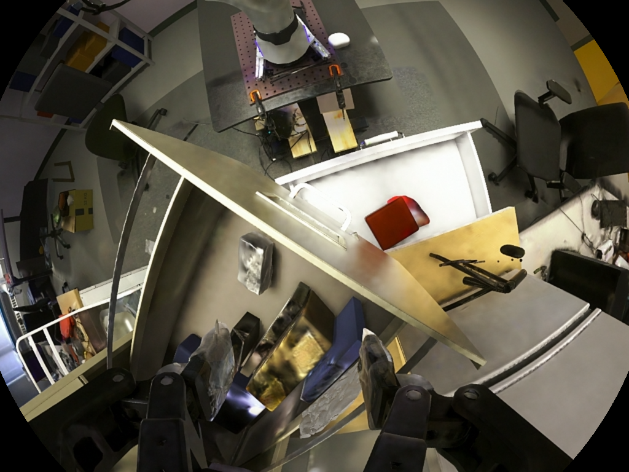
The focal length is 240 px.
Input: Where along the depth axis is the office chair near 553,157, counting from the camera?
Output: Estimated at 78.2 centimetres.
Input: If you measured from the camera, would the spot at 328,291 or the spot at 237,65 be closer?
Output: The nearer one is the spot at 328,291.
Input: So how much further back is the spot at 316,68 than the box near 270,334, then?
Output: That's about 21.8 centimetres.
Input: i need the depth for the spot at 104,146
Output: Approximately 105.7 centimetres.
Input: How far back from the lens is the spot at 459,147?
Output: I'd estimate 60.2 centimetres.
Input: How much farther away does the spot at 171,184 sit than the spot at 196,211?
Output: Roughly 119.5 centimetres farther from the camera.
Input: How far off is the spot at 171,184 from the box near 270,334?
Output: 163.8 centimetres
